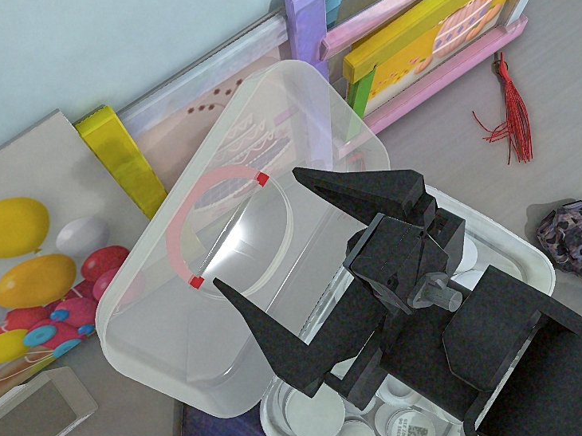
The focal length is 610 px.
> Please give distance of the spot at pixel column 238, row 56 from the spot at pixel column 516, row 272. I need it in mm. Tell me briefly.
Best guess: 272 mm.
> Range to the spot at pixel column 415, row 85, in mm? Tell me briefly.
About 535 mm from the camera.
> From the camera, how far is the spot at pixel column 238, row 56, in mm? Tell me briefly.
The spot at pixel column 238, row 56 sits about 356 mm away.
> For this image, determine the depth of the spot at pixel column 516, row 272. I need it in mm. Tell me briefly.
Maybe 476 mm.
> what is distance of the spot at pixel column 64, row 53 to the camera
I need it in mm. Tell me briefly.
262 mm.
